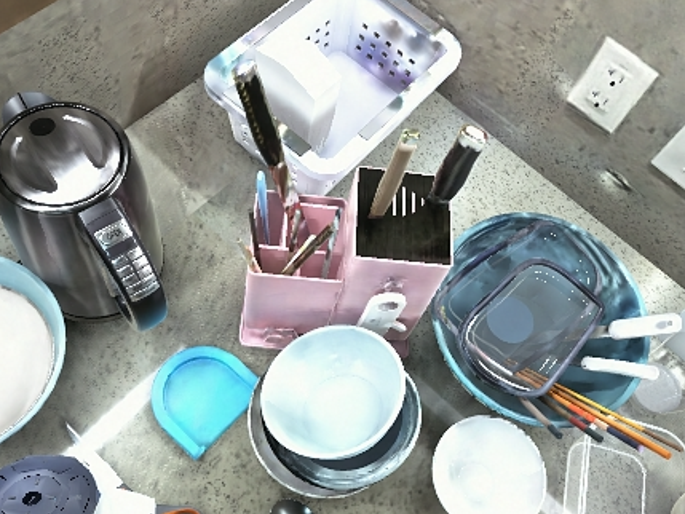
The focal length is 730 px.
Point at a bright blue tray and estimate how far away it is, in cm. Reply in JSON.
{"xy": [189, 383], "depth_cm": 84.0}
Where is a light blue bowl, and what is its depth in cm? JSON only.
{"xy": [347, 382], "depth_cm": 81.2}
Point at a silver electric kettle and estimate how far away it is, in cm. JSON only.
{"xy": [88, 260], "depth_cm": 72.3}
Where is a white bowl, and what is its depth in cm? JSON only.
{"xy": [497, 470], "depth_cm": 85.0}
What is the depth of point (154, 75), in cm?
94.1
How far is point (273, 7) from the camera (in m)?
1.056
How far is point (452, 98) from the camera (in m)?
1.079
